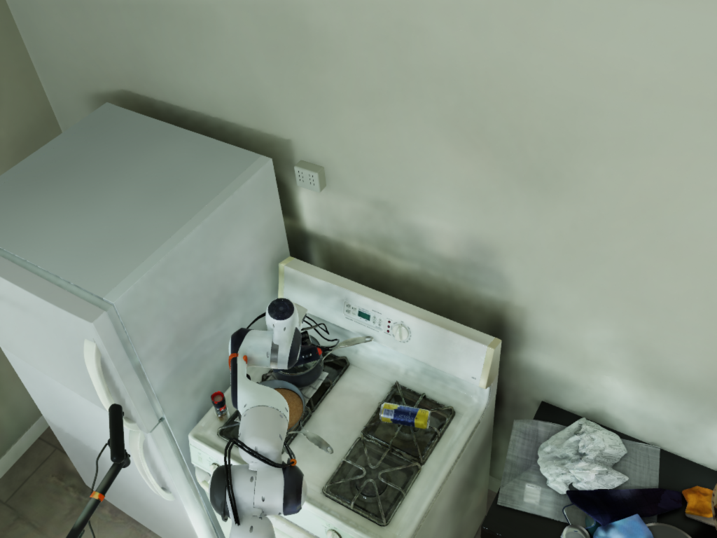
Query: If you measured straight from the dark grey saucepan at (x=302, y=378) to the crumpled white cloth at (x=588, y=466) with a ruler, what would you get? Roughly is fine. Reply in plain English.
Result: 0.9 m
Query: The crumpled white cloth at (x=588, y=466) is how far from the camera? Roughly is fine. Reply in plain English.
Result: Looks like 2.2 m.
Query: What's the depth of the grey frying pan at (x=323, y=445) in this frame? Roughly is fine. Reply in plain English.
Result: That's 2.1 m.
Query: Please identify which of the freezer door at (x=54, y=318) and the dark grey saucepan at (x=302, y=378) is nearest the camera. Reply in plain English.
Result: The freezer door is closer.
Query: Looking at this photo, what's the depth of the dark cloth at (x=603, y=508)? Roughly is fine. Reply in plain English.
Result: It's roughly 2.2 m from the lens.
